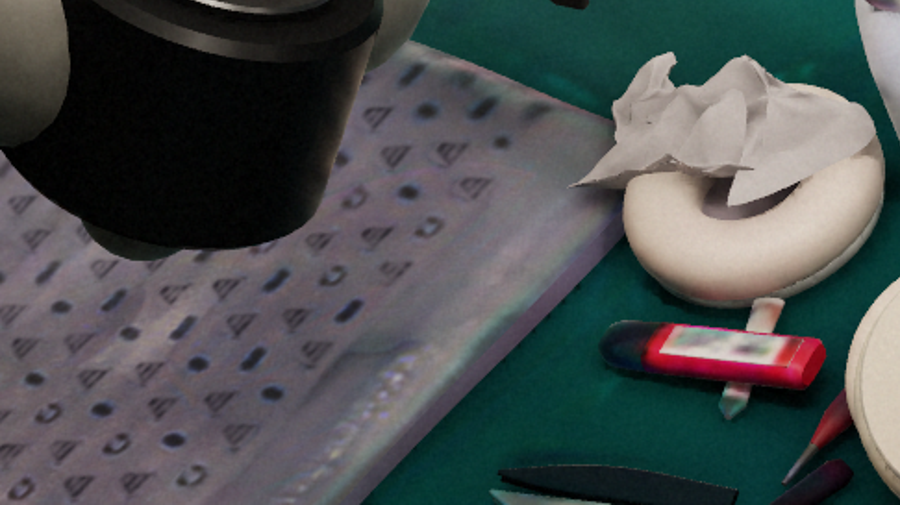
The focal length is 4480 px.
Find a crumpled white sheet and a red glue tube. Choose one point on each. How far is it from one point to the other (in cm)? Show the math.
Crumpled white sheet: pixel (767, 113), depth ≈ 157.8 cm
Red glue tube: pixel (712, 359), depth ≈ 152.1 cm
Gap across the image ≈ 8.4 cm
Depth gap = 157.8 - 152.1 = 5.7 cm
Distance = √(gap across the image² + depth gap²) = √(8.4² + 5.7²) = 10.2 cm
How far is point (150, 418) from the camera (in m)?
1.589
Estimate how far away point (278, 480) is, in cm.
154.5
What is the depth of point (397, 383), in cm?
156.2
